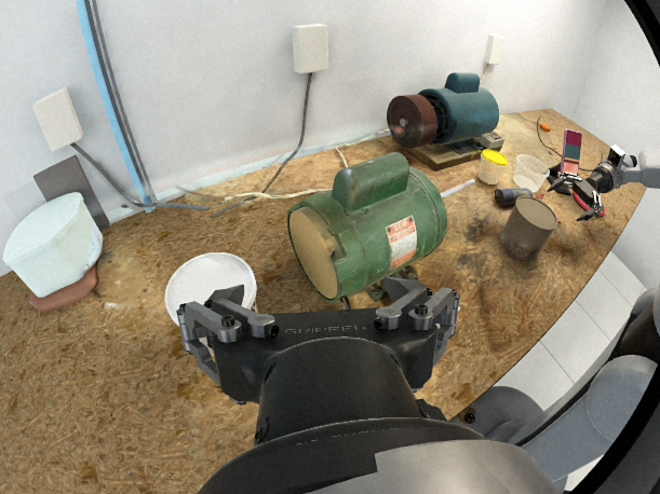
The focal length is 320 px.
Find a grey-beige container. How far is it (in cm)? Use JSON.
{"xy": [531, 216], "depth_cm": 52.6}
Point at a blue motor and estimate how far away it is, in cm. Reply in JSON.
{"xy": [473, 111], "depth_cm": 72.7}
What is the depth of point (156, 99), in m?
0.556
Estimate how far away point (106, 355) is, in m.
0.451
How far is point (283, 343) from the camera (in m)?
0.115
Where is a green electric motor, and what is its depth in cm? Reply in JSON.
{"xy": [392, 219], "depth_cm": 43.4}
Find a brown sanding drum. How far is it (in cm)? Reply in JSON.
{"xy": [417, 118], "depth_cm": 69.4}
